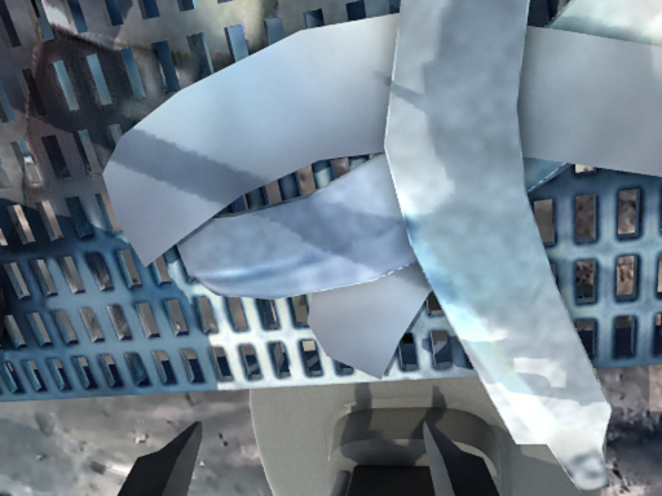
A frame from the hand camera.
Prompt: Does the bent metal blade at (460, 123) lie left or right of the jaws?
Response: right

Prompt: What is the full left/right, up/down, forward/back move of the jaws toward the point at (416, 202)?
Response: right by 48 mm, up by 73 mm, forward by 76 mm

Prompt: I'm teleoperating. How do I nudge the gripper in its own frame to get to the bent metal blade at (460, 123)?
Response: right by 64 mm, up by 110 mm, forward by 63 mm

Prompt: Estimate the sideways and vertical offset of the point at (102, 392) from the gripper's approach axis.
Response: left by 150 mm, down by 68 mm

